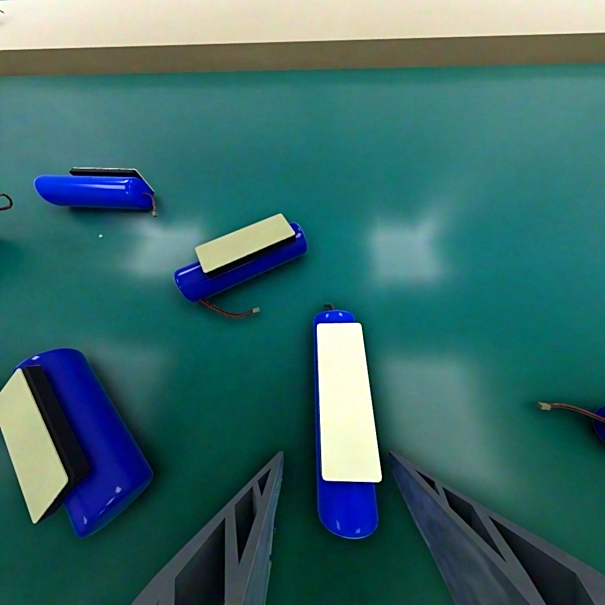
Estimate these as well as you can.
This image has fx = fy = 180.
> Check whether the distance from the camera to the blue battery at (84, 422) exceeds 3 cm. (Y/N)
Y
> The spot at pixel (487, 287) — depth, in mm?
Around 95 mm
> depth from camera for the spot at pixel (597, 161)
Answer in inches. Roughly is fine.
Around 5 in
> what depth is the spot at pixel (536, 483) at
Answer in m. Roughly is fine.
Around 0.06 m
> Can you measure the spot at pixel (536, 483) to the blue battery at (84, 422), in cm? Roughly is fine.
Around 16 cm
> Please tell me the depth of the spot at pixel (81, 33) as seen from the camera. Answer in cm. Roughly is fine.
Around 24 cm
